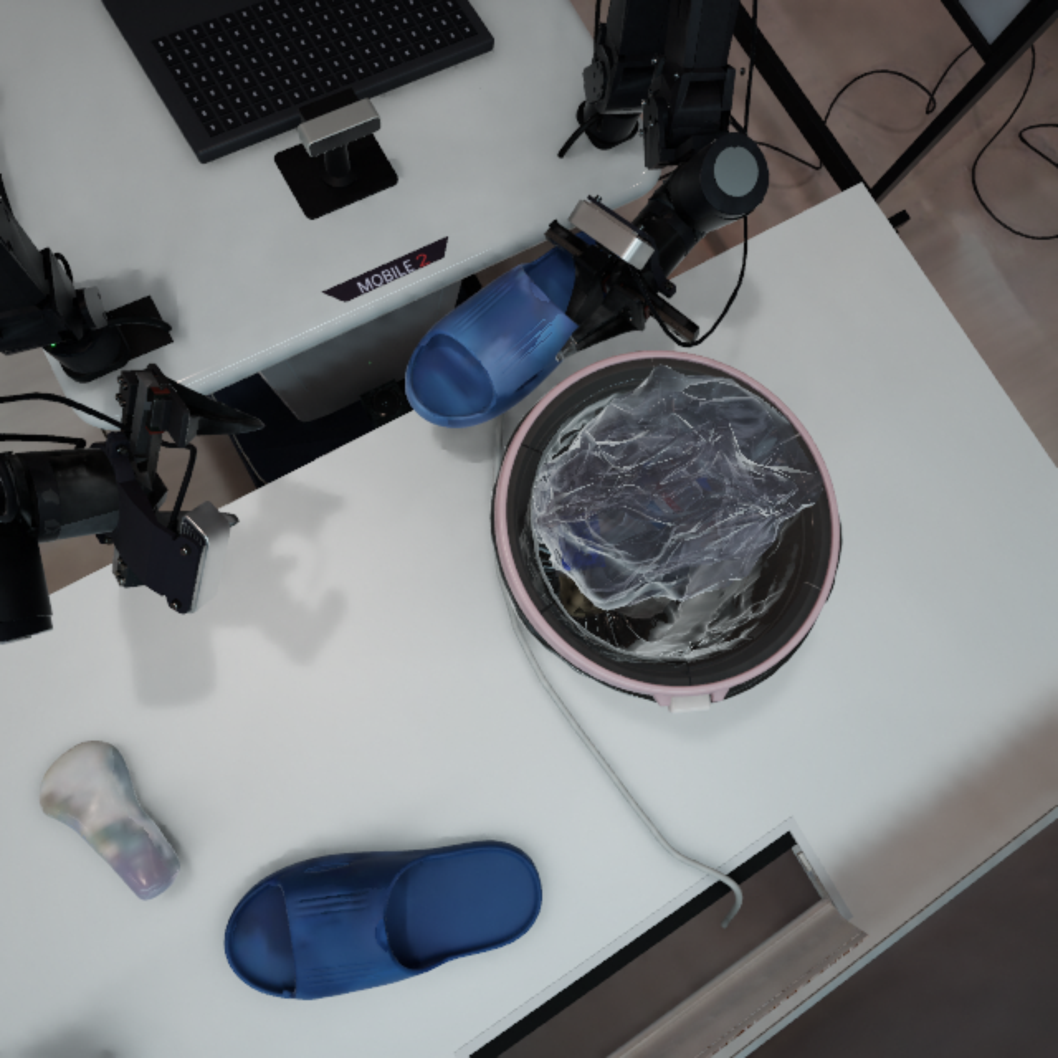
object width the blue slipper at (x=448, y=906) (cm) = 11.0
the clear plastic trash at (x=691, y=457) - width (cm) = 18.3
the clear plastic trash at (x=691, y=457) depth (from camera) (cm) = 54.2
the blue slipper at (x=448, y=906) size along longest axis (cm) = 27.7
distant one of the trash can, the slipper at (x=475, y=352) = slipper
